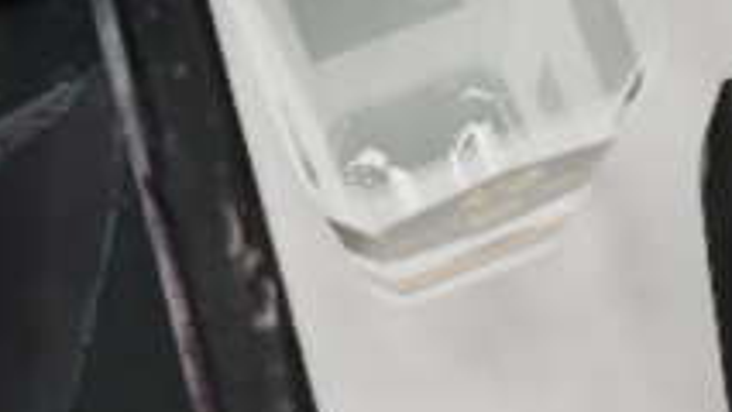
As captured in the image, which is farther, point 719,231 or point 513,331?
point 513,331

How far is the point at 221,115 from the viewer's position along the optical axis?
0.434 metres

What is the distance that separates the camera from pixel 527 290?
1.321ft

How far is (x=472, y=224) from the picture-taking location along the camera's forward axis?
0.285m

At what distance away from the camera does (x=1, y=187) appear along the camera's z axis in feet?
0.384

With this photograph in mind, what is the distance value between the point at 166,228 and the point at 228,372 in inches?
1.94

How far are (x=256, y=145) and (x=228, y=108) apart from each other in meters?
0.025

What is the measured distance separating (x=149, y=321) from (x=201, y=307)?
0.022 meters

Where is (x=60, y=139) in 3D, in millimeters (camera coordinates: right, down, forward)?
(-29, -7, 132)

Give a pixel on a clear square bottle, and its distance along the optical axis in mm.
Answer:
(390, 94), 208 mm

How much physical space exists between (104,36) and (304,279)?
10.7 cm

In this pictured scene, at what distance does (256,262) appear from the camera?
1.393 ft

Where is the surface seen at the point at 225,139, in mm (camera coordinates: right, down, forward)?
(-45, -21, 433)

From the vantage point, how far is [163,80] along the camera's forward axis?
0.437 meters

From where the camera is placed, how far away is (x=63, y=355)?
0.140 m

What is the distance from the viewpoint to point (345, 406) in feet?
1.313
